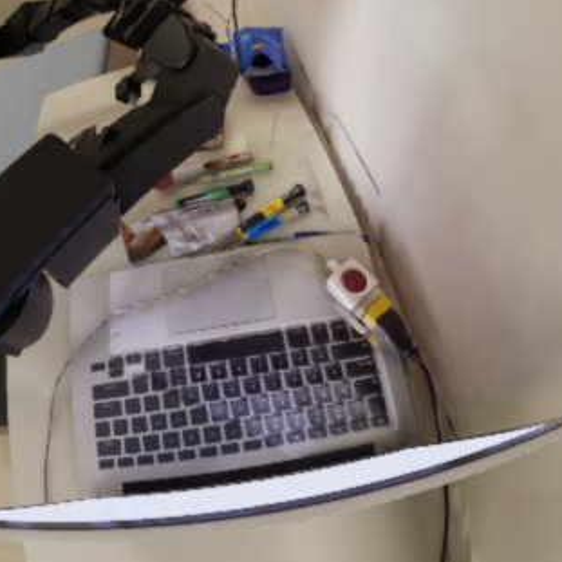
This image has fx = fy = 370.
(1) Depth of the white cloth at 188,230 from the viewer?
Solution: 41.4 cm
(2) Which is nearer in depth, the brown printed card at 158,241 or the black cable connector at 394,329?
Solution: The black cable connector
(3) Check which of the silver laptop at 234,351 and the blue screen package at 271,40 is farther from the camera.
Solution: The blue screen package
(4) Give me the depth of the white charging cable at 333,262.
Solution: 36.3 cm
